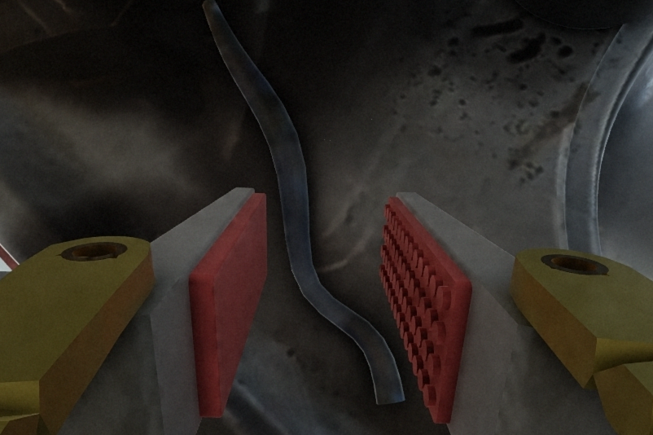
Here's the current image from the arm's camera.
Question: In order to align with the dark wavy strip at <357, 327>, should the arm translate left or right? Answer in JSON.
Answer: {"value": "right"}

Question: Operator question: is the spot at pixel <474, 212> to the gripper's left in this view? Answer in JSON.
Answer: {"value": false}

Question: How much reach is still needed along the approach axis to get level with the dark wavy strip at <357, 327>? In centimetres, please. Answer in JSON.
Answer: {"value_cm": 2.7}

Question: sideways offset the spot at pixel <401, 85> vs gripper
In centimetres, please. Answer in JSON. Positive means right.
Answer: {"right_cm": 3.0}

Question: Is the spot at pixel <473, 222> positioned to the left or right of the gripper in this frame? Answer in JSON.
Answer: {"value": "right"}

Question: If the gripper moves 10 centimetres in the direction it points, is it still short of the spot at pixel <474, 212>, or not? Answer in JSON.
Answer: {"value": false}

